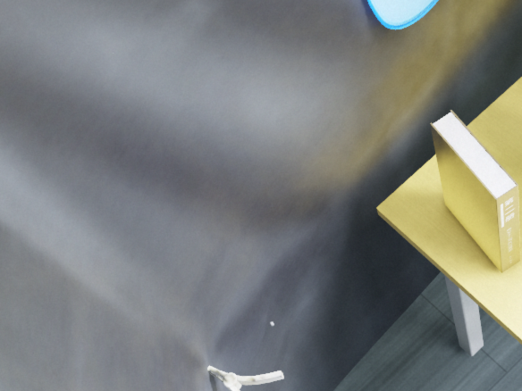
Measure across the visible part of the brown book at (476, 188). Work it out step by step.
Actual span ≈ 22.4 cm
Edge pixels: (431, 133), (520, 241)
Span in the image = √((520 - 431)² + (241 - 133)²) = 140 px
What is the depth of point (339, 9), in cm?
116.7
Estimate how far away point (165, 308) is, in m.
1.136
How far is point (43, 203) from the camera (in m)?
0.893
